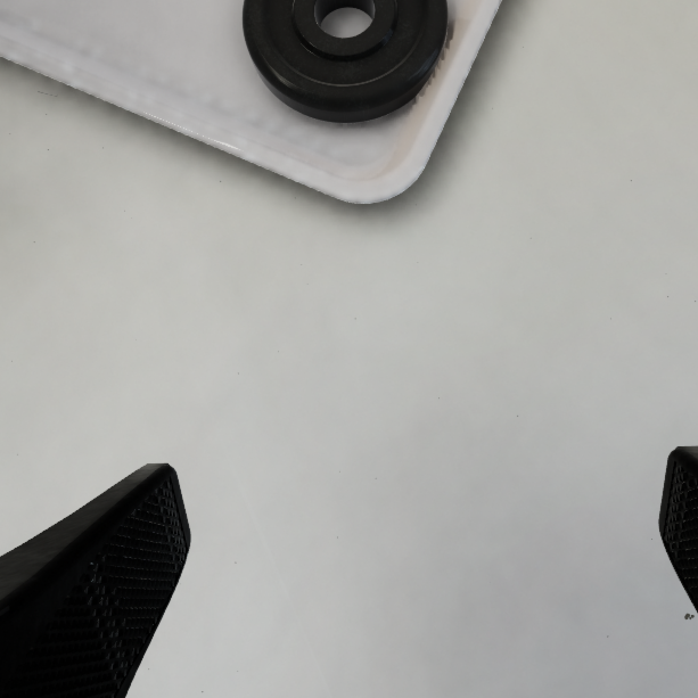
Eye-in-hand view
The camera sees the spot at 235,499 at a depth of 271 mm.
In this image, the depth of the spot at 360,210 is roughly 289 mm.
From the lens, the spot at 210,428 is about 277 mm away.
